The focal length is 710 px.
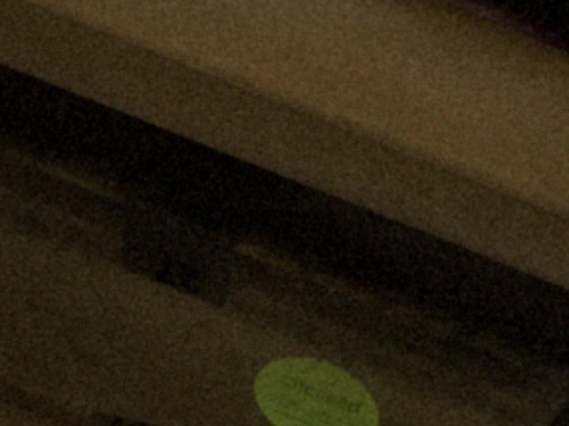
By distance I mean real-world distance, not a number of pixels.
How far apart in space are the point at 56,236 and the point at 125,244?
3.6 centimetres

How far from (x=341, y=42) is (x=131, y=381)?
23.4 centimetres

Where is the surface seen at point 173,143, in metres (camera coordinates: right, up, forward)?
(-0.049, 0.031, 0.342)

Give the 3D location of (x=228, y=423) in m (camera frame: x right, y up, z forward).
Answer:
(-0.028, -0.110, 0.371)

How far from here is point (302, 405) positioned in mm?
341

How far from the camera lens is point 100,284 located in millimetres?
344

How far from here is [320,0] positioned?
237 mm

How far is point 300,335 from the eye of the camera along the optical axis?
0.316m

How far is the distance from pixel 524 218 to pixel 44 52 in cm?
13.3

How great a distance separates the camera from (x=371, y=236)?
0.317 metres

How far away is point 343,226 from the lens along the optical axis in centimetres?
31.9

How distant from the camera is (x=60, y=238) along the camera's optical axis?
33.6cm

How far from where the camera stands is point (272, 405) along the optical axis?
34.9cm

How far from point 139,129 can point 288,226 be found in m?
0.087

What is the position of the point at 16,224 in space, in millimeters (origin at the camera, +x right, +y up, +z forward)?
(-118, -7, 341)

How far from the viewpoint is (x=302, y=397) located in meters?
0.338
